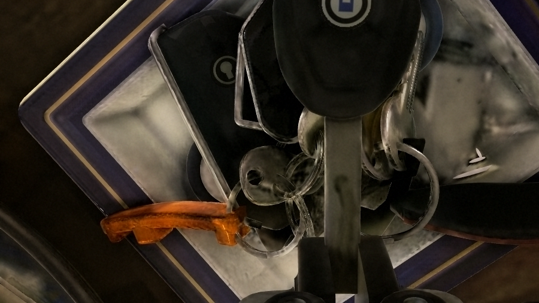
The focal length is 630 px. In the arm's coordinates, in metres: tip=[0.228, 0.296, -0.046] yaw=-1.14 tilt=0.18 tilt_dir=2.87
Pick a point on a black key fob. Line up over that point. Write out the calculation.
Black key fob: pixel (279, 174)
Going straight down, the gripper lands at: (350, 202)
Error right in the image: about -0.020 m
Error up in the image: about 0.012 m
Image right, in the arm's axes = (cos(yaw), sin(yaw)) = (cos(-1.14), sin(-1.14)) = (0.418, -0.909)
Image up, in the arm's axes = (-sin(yaw), cos(yaw)) = (0.909, 0.418)
Move = error right * image right + error up * image up = -0.020 * (0.418, -0.909) + 0.012 * (0.909, 0.418) = (0.003, 0.023) m
New position = tip + move = (0.228, 0.296) + (0.003, 0.023) = (0.231, 0.319) m
Distance to move = sqrt(0.003^2 + 0.023^2) = 0.023 m
Lined up to begin with (within 0.02 m)? 0.023 >= 0.02, so no
